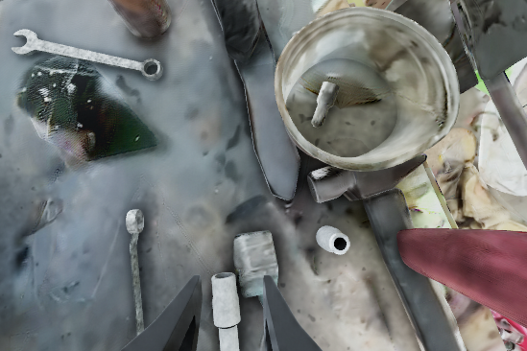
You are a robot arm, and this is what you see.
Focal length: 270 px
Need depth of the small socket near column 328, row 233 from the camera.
About 9.0 in.
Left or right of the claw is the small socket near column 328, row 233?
The small socket near column 328, row 233? right.
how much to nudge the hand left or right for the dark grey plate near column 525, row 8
Approximately 10.4 in to the right.
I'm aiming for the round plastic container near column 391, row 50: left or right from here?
Should be right.
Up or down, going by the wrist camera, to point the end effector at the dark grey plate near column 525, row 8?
Up.
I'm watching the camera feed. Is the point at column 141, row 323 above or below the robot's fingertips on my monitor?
In the frame, the point at column 141, row 323 is below the robot's fingertips.
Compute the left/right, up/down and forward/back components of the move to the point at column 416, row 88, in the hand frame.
It's 5.0 in to the right, 2.7 in up and 4.5 in forward.
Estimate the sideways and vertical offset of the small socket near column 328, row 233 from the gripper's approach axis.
In the tool frame, pointing the fingers straight at the small socket near column 328, row 233 calls for a shift of 2.9 in to the right and 1.9 in down.
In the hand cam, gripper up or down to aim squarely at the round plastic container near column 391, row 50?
Needs to go up.
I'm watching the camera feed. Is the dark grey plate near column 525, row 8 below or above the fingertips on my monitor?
The dark grey plate near column 525, row 8 appears above the fingertips in the frame.
